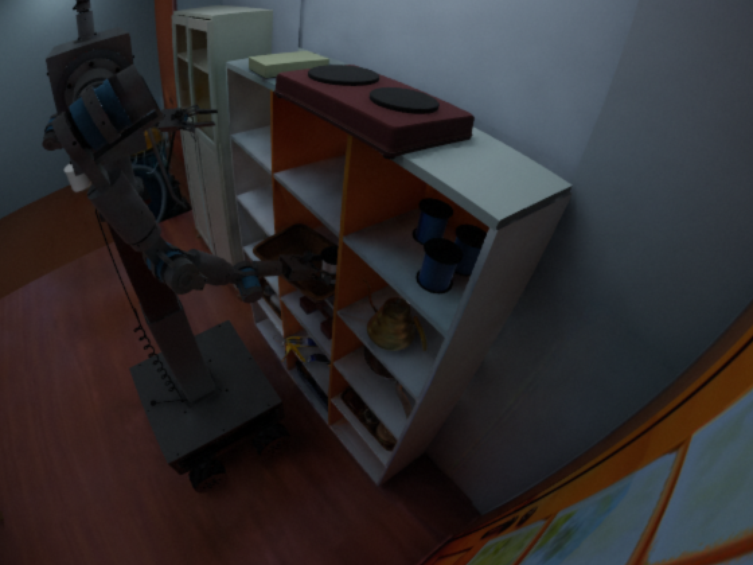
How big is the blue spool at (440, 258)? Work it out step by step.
Actual span ≈ 12.9 cm
Endpoints: (432, 292), (446, 239)
Span in the image = sqrt((446 - 432)^2 + (292 - 239)^2) = 55 px
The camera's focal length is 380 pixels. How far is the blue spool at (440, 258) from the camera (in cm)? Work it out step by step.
Distance = focal length * actual span / span in the image = 380 * 12.9 / 55 = 89.1 cm
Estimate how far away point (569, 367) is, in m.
0.929
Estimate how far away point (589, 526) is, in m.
0.435
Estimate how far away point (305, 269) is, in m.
1.118
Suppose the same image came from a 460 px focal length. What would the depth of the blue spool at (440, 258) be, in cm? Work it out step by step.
Distance = focal length * actual span / span in the image = 460 * 12.9 / 55 = 107.9 cm
